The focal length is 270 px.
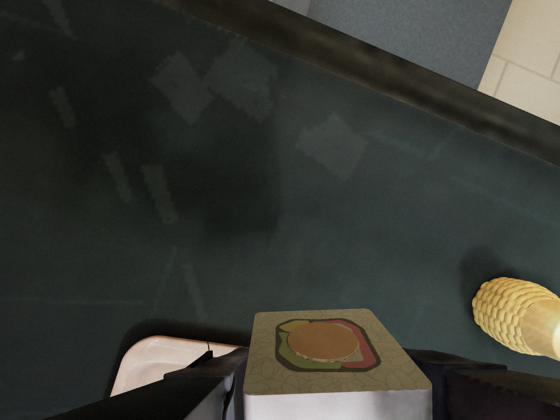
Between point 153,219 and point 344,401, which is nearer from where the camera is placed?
point 344,401

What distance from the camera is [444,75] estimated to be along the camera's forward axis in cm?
92.7

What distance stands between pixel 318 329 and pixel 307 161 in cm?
9.5

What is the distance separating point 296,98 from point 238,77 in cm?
3.3

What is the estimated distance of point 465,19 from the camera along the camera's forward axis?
92.6cm

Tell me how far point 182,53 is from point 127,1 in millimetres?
38

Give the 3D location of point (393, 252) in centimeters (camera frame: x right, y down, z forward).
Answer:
(6.4, 2.4, 15.2)

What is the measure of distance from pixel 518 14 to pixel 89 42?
135.7 centimetres

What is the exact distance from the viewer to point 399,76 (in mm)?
151

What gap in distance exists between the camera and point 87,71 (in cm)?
13.9

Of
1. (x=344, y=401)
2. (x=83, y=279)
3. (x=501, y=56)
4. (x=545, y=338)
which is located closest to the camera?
(x=344, y=401)

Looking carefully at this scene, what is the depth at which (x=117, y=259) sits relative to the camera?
14.3 cm

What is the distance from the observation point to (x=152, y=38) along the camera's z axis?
0.461 ft

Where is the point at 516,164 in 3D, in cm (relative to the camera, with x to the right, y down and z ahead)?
(13.4, -2.6, 15.5)

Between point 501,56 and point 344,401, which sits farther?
point 501,56

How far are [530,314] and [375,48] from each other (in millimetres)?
154

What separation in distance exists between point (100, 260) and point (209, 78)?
113 mm

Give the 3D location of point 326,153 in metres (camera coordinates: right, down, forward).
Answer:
(0.025, -0.031, 0.148)

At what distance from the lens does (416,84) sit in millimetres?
151

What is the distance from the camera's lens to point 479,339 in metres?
0.16

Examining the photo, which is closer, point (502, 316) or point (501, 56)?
point (502, 316)

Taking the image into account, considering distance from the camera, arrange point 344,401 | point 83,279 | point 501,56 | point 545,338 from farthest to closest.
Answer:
point 501,56
point 83,279
point 545,338
point 344,401

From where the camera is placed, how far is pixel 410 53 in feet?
3.01
